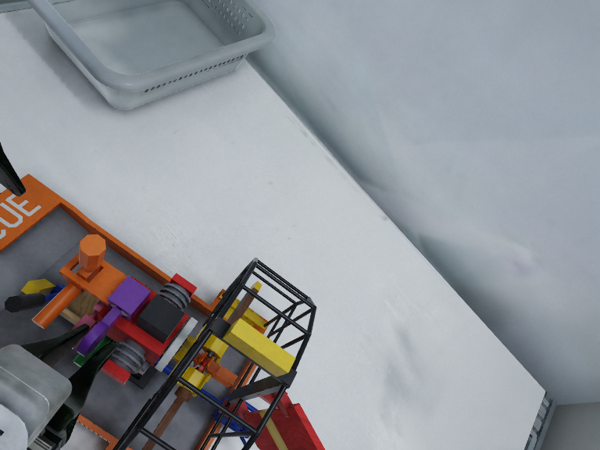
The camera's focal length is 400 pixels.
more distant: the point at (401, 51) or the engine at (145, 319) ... The point at (401, 51).
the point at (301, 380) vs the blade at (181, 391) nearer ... The blade at (181, 391).
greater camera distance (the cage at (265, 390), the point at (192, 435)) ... The point at (192, 435).
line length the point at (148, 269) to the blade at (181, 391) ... 8.3 in.
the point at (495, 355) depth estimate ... 29.7 in.
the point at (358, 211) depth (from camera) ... 30.4 in.
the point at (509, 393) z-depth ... 28.6 in.
